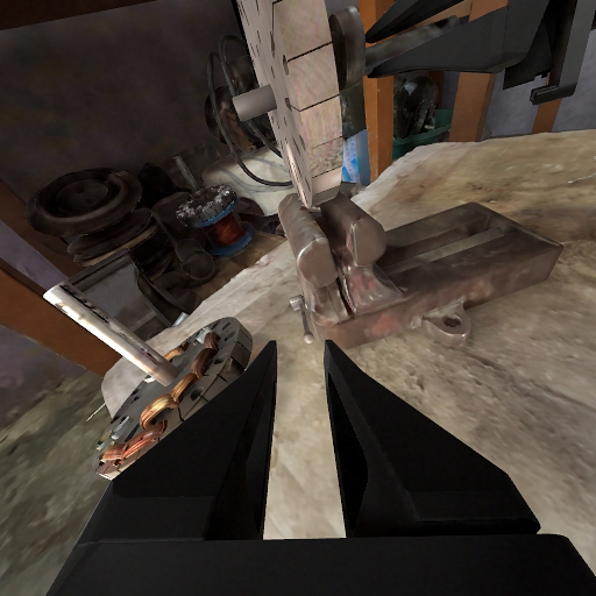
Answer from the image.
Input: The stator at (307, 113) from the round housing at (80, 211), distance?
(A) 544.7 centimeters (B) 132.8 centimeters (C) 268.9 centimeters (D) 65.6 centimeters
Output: D
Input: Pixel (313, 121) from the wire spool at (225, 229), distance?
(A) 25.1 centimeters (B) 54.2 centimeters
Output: B
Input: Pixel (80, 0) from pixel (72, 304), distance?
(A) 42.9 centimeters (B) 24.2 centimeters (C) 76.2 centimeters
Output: C
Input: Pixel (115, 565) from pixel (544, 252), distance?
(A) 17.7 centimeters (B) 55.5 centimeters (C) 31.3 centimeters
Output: C
